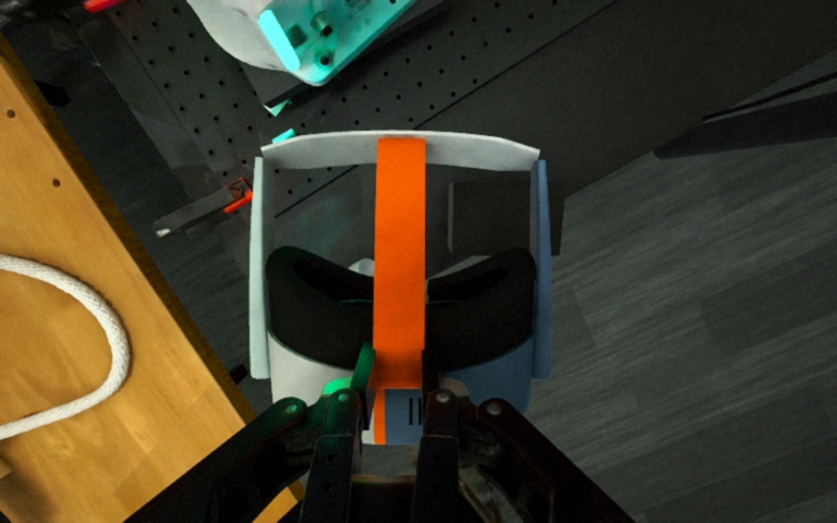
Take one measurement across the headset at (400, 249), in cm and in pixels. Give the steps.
True span ~ 16.9 cm
Edge pixels: (400, 130), (400, 444)
Apparent span = 444 - 130 = 314 px
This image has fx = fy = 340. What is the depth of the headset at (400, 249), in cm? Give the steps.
Depth = focal length * true span / apparent span = 340 * 16.9 / 314 = 18.3 cm
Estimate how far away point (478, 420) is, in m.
0.12
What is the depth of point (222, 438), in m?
0.45
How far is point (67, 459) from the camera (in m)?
0.45
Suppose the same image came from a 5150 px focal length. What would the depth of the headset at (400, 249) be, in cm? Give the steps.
Depth = focal length * true span / apparent span = 5150 * 16.9 / 314 = 277.2 cm
